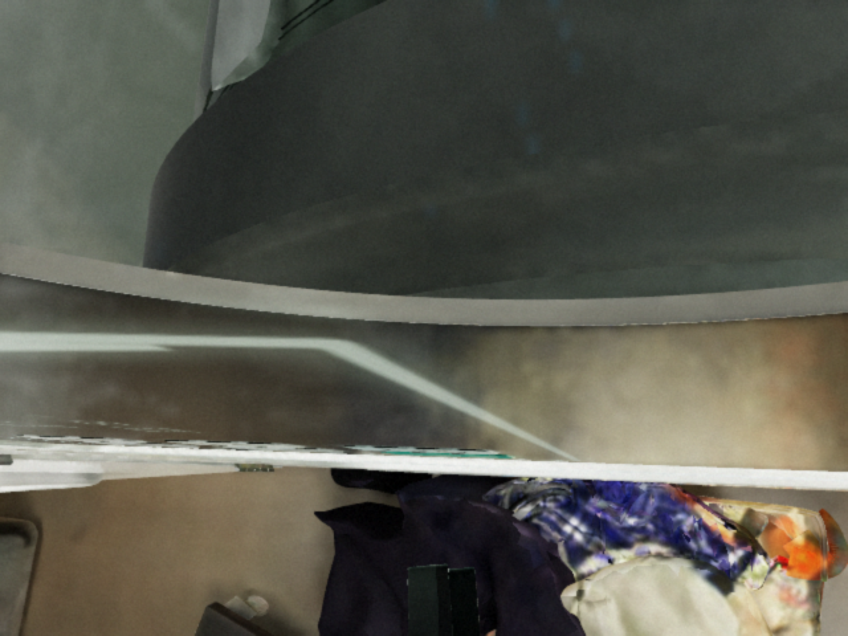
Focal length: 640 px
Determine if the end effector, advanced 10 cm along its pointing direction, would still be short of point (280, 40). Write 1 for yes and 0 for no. 1
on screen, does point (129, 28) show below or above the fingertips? Above
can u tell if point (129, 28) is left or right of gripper Left
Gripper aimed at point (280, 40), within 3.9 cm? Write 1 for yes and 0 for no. 0
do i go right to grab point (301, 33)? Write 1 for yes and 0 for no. 0
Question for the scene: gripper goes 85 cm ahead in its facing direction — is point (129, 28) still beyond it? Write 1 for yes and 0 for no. 0
